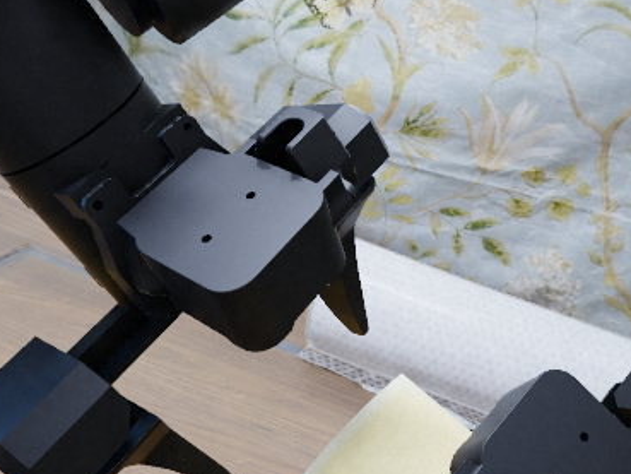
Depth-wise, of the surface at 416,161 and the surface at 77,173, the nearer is the surface at 77,173.
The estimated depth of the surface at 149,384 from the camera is 27.0 inches.
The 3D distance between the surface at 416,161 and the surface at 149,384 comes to 16.6 inches.
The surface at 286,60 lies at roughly 35.6 inches from the camera.
